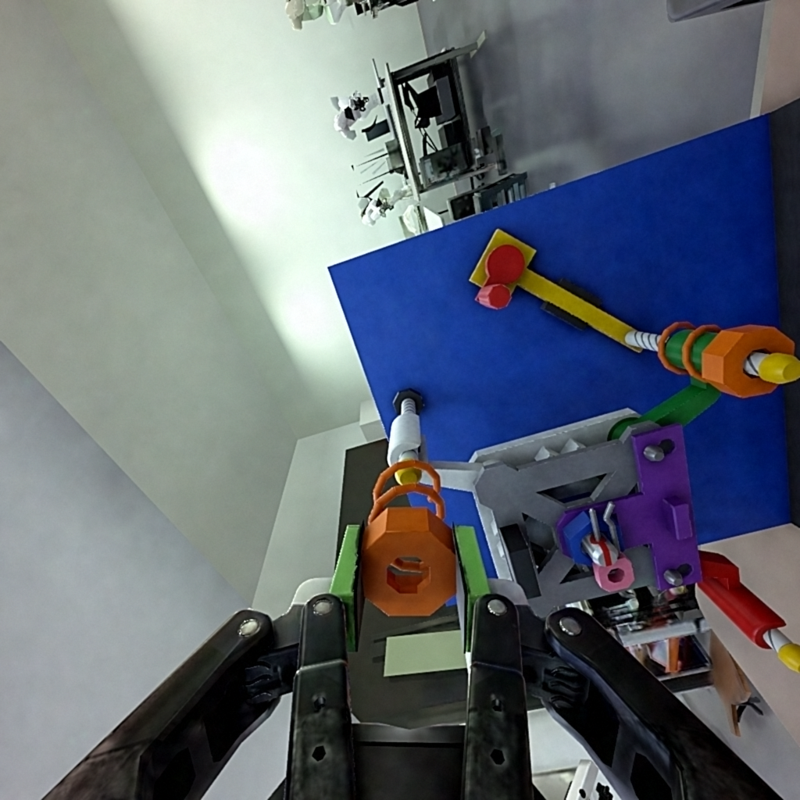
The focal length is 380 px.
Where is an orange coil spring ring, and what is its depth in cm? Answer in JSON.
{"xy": [416, 596], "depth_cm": 14.1}
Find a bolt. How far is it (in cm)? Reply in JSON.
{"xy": [606, 556], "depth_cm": 24.1}
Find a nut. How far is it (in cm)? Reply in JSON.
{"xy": [580, 557], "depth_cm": 25.8}
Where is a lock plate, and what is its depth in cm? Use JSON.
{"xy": [669, 519], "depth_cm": 25.7}
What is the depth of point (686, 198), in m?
0.30
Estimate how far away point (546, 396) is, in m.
0.35
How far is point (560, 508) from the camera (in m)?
0.27
